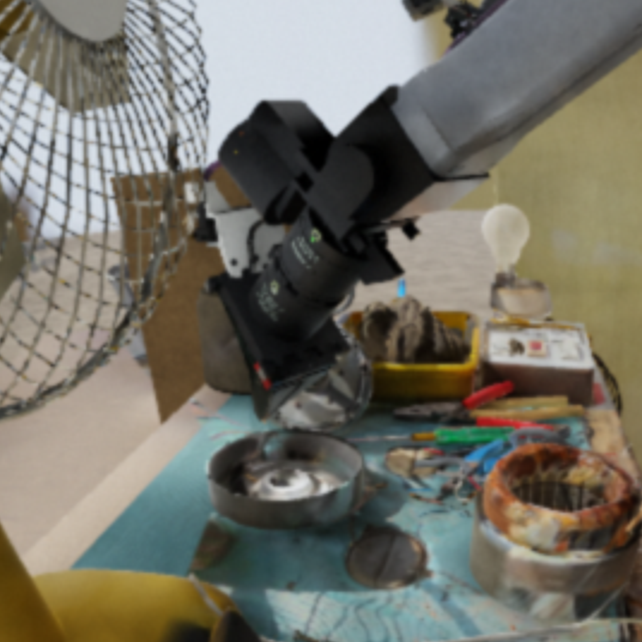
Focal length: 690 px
lens-to-silver motor end cover located at x=300, y=458 distance ... 627mm
camera depth of the motor stator located at x=533, y=537 ... 403mm
the surface at x=259, y=396 z distance from camera ... 558mm
the white switch box located at x=554, y=355 camera depth ... 766mm
the crumpled dirty rag located at x=398, y=334/the surface at x=264, y=348 closer to camera ... the surface at x=264, y=348
